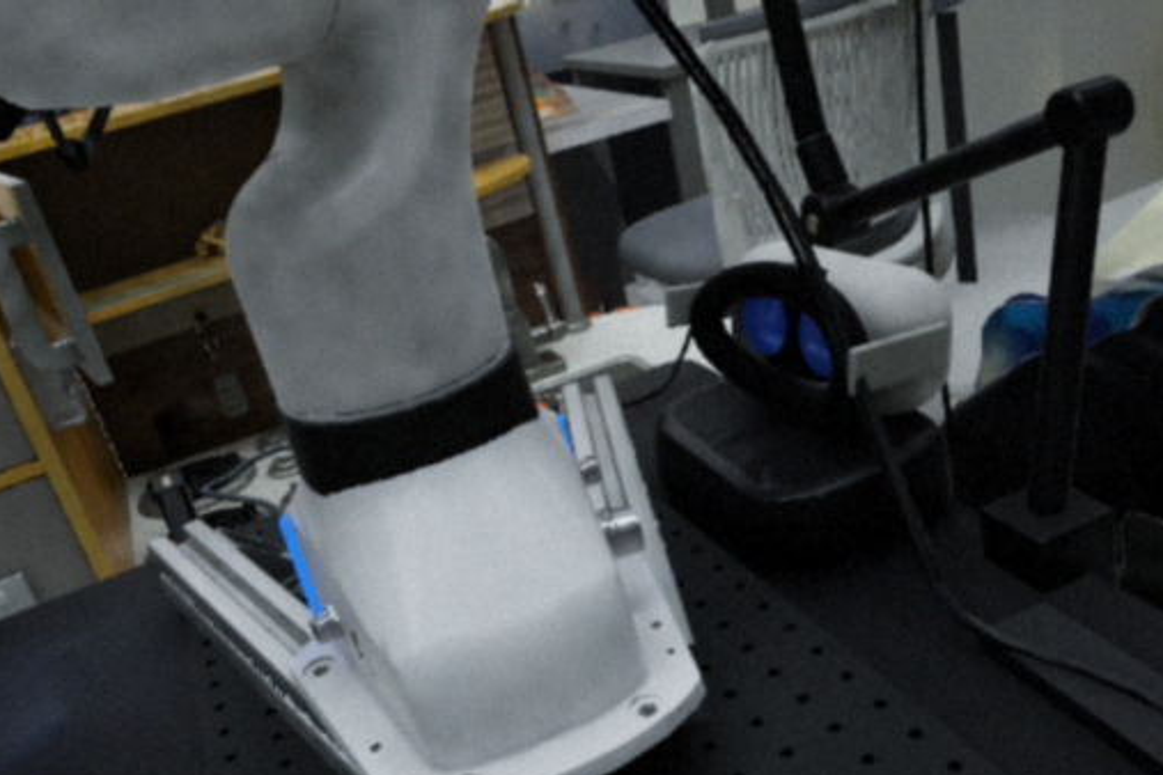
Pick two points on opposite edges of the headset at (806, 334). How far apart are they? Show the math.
Real size ≈ 10.6 cm
Edges: (789, 414), (825, 250)
Apparent size = sqrt((825 - 789)^2 + (414 - 250)^2) = 168 px
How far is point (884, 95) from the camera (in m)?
1.840
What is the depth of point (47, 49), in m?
0.366
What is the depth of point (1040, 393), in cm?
59.1
